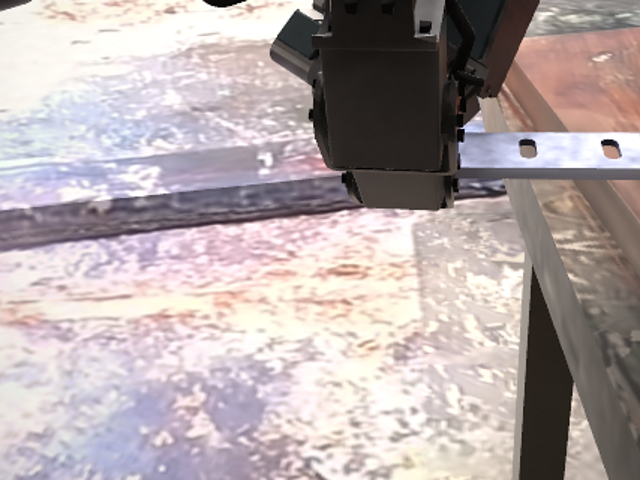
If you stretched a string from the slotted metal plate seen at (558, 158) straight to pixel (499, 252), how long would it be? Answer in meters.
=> 1.41 meters
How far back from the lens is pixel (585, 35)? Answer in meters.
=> 0.57 meters
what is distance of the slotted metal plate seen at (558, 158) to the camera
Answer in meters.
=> 0.35 meters
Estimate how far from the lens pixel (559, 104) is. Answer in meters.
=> 0.48 meters
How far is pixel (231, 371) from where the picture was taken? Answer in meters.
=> 1.50 meters
